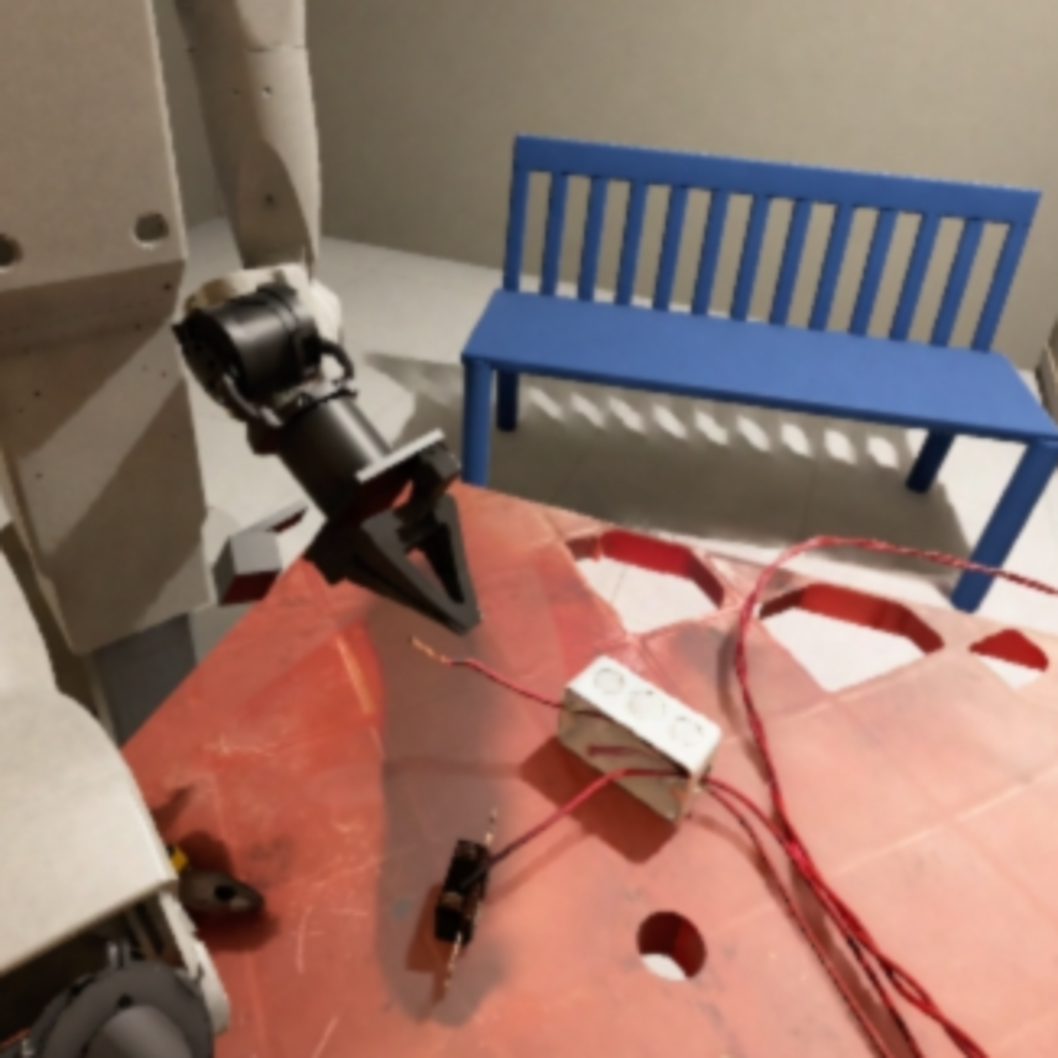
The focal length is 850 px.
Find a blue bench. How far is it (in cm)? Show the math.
Position in the image: (926, 391)
Edge pixels: (490, 296), (1025, 380)
Size in the image = √((1025 - 490)² + (380 - 296)²) = 542 px
Actual size ≈ 126.1 cm
Depth = focal length · actual size / size in the image = 850 · 126.1 / 542 = 197.8 cm
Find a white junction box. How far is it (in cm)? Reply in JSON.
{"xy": [647, 709], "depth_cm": 60.2}
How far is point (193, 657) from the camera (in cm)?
110.8
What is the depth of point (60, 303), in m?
0.754
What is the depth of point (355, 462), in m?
0.492
